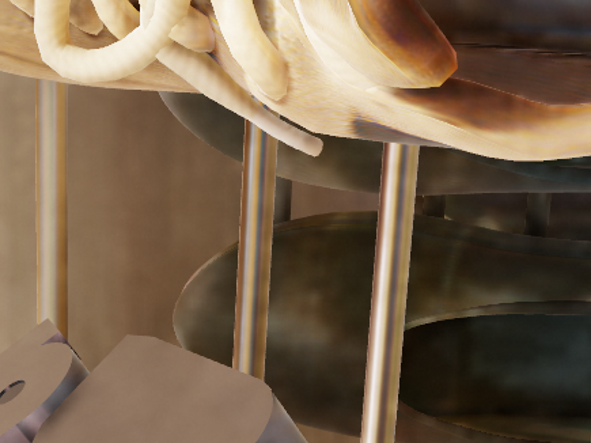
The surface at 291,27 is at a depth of 202 mm.
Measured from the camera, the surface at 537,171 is 370 mm away.
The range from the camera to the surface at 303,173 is 420 mm.
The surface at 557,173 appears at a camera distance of 368 mm.
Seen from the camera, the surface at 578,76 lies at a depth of 250 mm.
